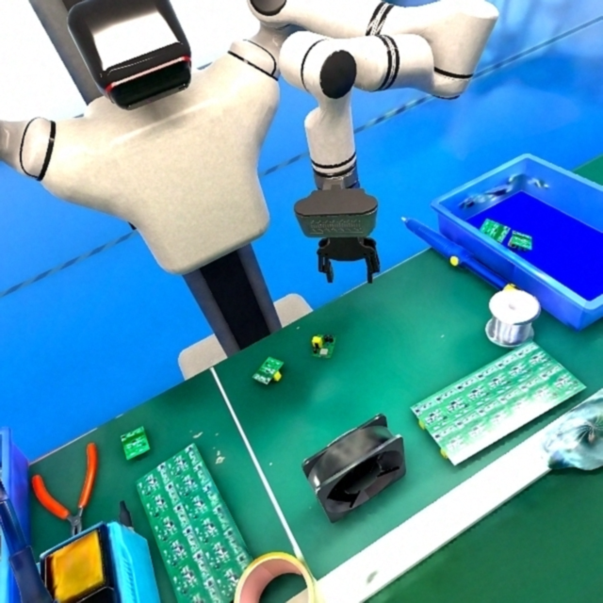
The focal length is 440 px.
Between the blue soldering iron seen at column 38, row 594 and the soldering equipment seen at column 66, row 580, the nearer to the camera turns out to be the blue soldering iron.
In this photo, of the circuit board seen at column 270, row 369 and the light blue box seen at column 138, row 587, the one closer to the camera is the light blue box.
The depth of the point at column 224, row 120 is 61.5 cm.
From the viewpoint of this photo, the black fan seen at column 352, row 454 is 50.9 cm away.
